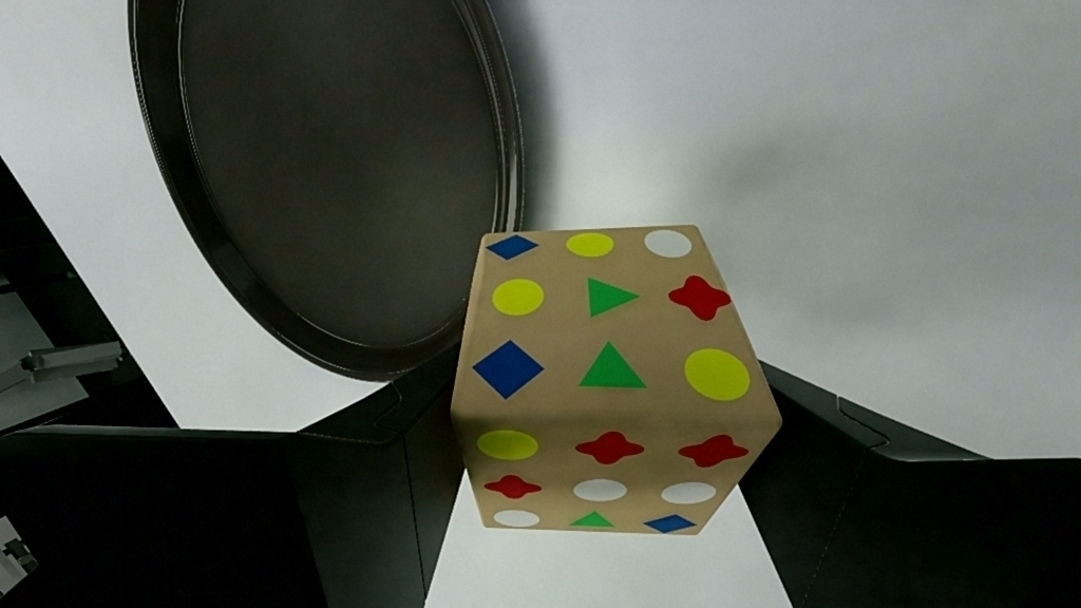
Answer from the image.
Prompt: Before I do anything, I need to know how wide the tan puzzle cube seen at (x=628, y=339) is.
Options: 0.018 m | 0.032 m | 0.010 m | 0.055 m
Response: 0.055 m

